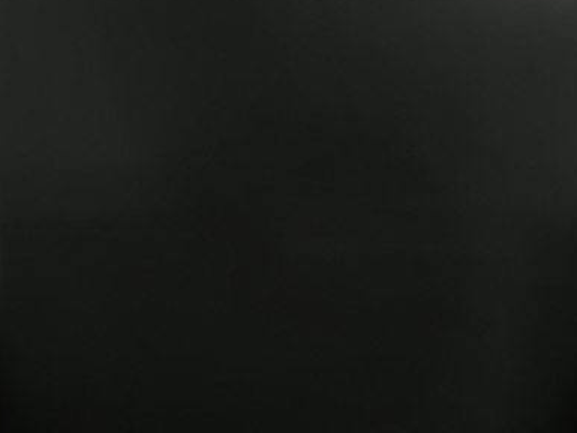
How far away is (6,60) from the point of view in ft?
0.42

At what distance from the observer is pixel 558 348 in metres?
0.14

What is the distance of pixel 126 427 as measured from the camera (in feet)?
0.46

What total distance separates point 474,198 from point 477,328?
1.5 cm

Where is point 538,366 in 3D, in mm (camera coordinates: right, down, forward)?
(28, 17, 137)

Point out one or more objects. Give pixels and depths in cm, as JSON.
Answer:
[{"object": "black rectangular slab", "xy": [360, 126], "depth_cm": 13.0}]

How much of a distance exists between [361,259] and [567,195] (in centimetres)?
2.4

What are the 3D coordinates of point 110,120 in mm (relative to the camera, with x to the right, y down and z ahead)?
(-19, -10, 130)

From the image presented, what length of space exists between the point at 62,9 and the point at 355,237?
0.04 meters

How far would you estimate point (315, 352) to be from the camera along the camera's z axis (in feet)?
0.45

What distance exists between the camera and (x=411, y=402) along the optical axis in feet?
0.45

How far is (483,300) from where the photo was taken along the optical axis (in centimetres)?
13.5

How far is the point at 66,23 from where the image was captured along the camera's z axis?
0.13 m

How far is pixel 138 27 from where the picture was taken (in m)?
0.13

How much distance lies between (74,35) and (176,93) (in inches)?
0.49
